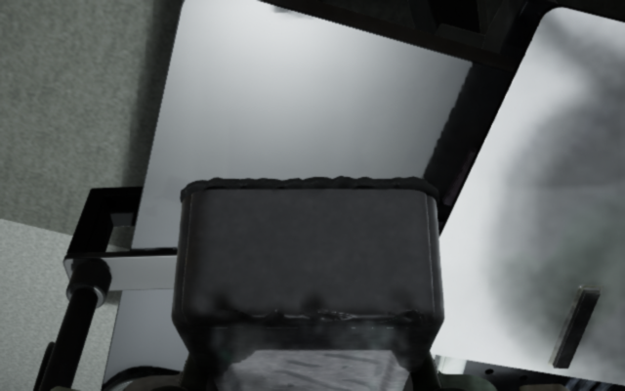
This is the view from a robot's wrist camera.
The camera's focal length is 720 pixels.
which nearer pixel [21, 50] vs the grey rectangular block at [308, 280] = The grey rectangular block at [308, 280].
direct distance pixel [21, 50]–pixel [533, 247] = 1.274m.
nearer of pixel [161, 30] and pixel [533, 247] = Pixel [533, 247].
